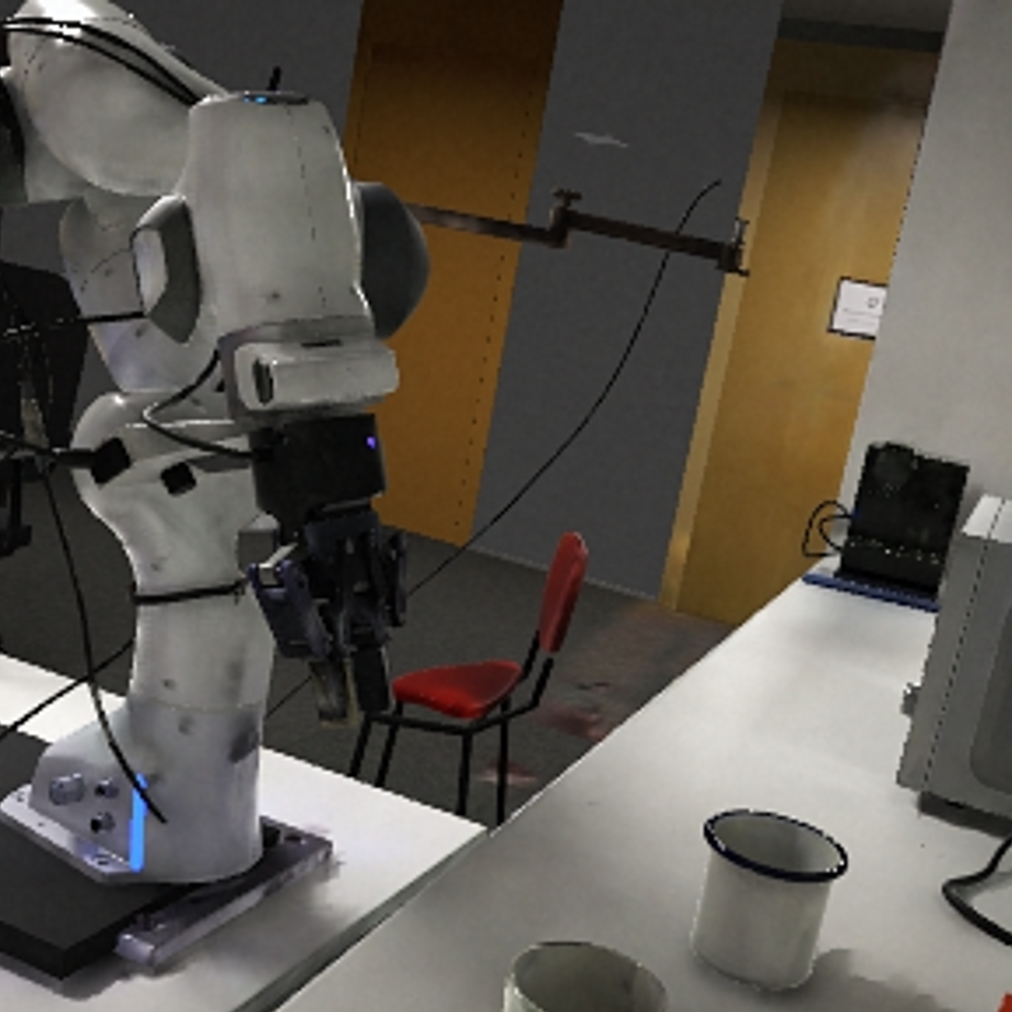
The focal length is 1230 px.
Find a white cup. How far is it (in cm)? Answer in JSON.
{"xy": [754, 926], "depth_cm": 75.3}
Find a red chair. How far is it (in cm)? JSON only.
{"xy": [558, 600], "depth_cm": 249.0}
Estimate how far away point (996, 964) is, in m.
0.854
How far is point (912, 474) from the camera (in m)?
2.125
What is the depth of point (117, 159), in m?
0.864
